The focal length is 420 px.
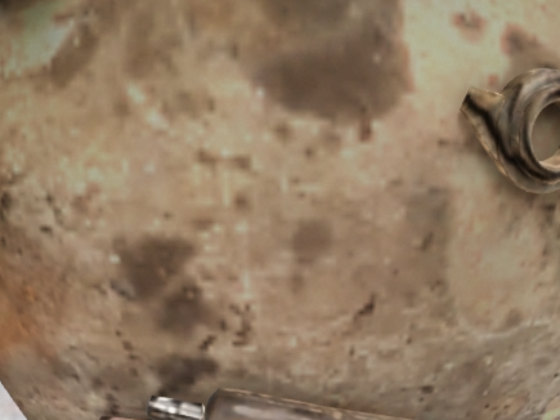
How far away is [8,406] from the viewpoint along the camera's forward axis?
0.581ft

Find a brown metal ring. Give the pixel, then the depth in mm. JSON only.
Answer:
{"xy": [514, 147], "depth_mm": 130}

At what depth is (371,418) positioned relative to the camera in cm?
16.3

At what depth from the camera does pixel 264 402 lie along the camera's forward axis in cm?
15.8

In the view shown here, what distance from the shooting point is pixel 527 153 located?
127 millimetres

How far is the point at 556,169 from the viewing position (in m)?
0.128

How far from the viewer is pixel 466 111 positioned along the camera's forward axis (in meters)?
0.131
